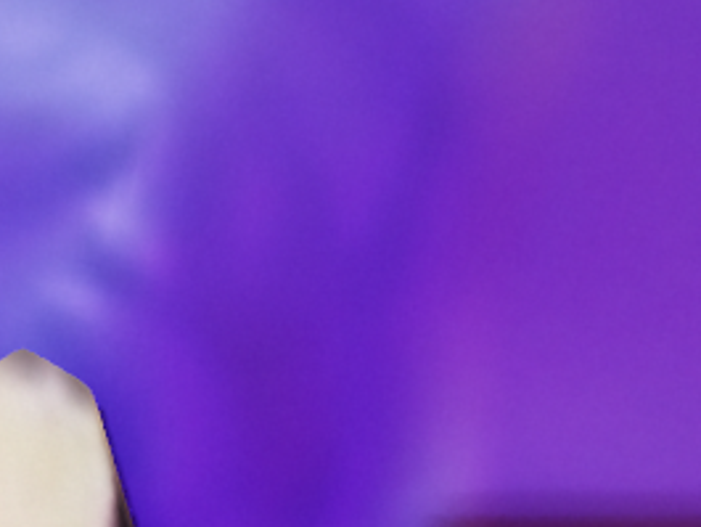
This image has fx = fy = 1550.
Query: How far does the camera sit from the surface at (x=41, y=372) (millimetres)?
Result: Approx. 123 mm.
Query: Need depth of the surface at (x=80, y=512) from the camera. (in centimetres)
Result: Approx. 12.1 cm.
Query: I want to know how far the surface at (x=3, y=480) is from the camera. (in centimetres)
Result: Approx. 12.0 cm.
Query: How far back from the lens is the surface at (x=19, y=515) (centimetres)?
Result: Approx. 12.0 cm.
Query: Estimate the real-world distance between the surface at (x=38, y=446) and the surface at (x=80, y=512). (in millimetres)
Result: Approx. 6 mm.
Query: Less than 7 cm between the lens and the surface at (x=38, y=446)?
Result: No.
